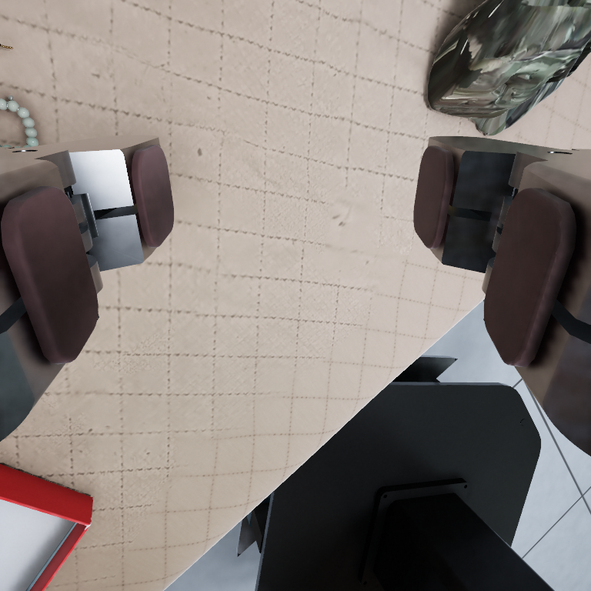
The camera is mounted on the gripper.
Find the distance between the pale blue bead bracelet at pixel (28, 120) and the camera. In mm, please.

231

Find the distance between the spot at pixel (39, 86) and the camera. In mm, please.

235

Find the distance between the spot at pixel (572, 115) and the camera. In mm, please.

371

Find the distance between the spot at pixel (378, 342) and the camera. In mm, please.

361

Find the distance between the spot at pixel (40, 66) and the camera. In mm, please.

233

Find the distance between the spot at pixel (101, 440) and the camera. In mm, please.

292

